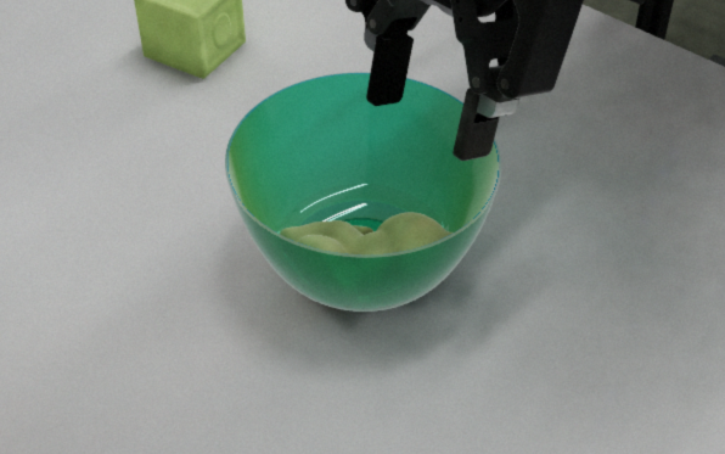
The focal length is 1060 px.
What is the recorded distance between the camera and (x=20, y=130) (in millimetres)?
717

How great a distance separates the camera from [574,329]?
599mm

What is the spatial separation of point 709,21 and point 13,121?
1.706 meters

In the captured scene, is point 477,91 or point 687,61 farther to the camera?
point 687,61

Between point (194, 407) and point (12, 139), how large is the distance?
25.9cm

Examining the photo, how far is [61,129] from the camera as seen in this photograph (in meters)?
0.718

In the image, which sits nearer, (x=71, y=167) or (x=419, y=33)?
(x=71, y=167)

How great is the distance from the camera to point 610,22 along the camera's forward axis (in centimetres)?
81.3

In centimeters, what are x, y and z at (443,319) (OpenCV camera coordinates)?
(4.6, 5.3, 60.4)

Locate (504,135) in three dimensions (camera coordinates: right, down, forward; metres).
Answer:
(0.097, -0.062, 0.718)

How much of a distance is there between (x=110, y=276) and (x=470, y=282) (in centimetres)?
21.2

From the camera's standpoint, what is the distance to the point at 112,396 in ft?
1.855

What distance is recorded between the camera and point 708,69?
772 mm

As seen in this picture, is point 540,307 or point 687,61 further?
point 687,61

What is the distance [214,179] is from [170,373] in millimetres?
154

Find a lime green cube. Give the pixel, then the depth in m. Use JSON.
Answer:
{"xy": [200, 33], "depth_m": 0.730}

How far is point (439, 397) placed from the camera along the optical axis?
0.566 metres

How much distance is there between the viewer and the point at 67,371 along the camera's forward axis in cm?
57.6
